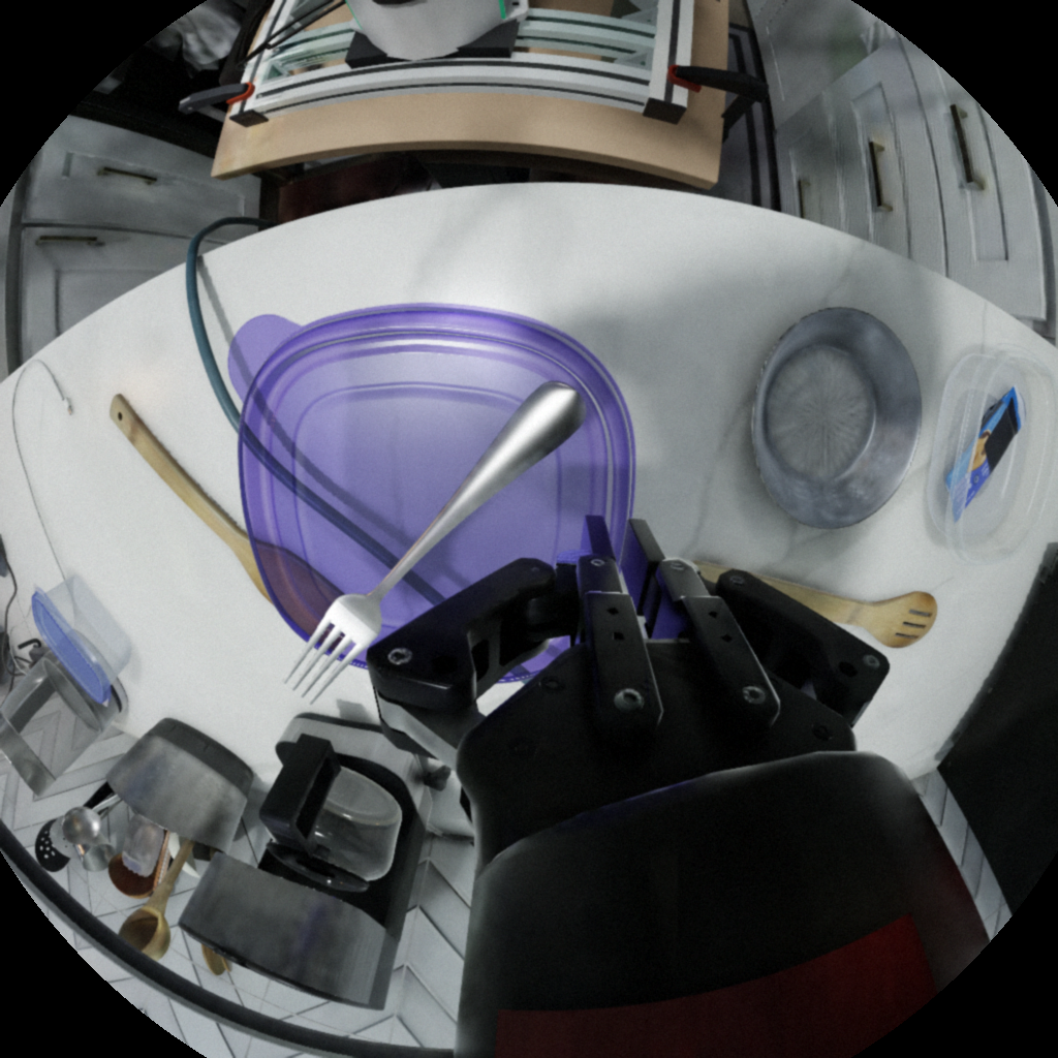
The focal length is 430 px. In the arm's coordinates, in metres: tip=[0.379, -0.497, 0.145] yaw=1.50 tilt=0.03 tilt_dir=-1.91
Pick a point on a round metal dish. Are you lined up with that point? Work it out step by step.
Round metal dish: at (822, 447)
Where the gripper would land: (593, 475)
Offset right in the image ≈ 0.149 m
Offset up in the image ≈ 0.036 m
Image right, in the arm's axes = (cos(yaw), sin(yaw)) = (cos(1.50), sin(1.50)) = (0.071, 0.997)
Image up, in the arm's axes = (-sin(yaw), cos(yaw)) = (-0.997, 0.071)
Move = offset right * image right + offset up * image up = 0.149 * (0.071, 0.997) + 0.036 * (-0.997, 0.071) = (-0.025, 0.151) m
New position = tip + move = (0.379, -0.497) + (-0.025, 0.151) = (0.354, -0.346) m
Distance to move = sqrt((-0.025)^2 + 0.151^2) = 0.153 m
Lined up (within 0.02 m)? 0.153 >= 0.02, so no
